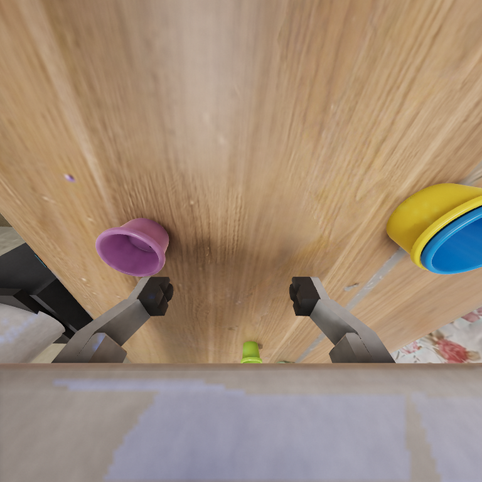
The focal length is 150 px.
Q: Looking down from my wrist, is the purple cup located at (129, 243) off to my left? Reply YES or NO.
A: YES
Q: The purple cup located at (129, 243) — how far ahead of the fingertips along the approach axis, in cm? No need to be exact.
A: 7 cm
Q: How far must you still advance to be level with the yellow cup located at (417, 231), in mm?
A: 50 mm
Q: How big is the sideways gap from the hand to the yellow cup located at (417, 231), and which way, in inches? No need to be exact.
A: 7 in right
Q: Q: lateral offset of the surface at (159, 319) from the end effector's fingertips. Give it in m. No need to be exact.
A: 0.15 m left
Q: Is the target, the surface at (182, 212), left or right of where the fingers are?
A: Left
